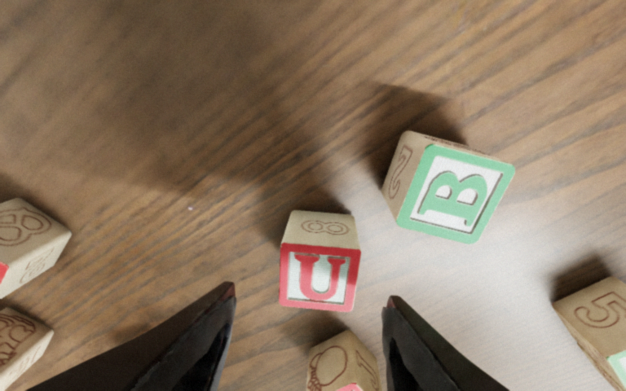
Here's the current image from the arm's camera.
sensor-to-spot at (186, 63) distance (cm) = 10.9
the spot at (116, 91) depth (from camera) (cm) = 11.5
measured depth of the spot at (216, 92) (cm) = 11.2
the spot at (480, 314) depth beyond the spot at (319, 140) (cm) = 2.8
the spot at (172, 78) depth (from camera) (cm) = 11.2
the spot at (298, 54) depth estimate (cm) = 10.6
line length the spot at (298, 54) to the spot at (172, 78) (cm) = 5.2
the spot at (480, 314) / the spot at (116, 91) distance (cm) = 20.3
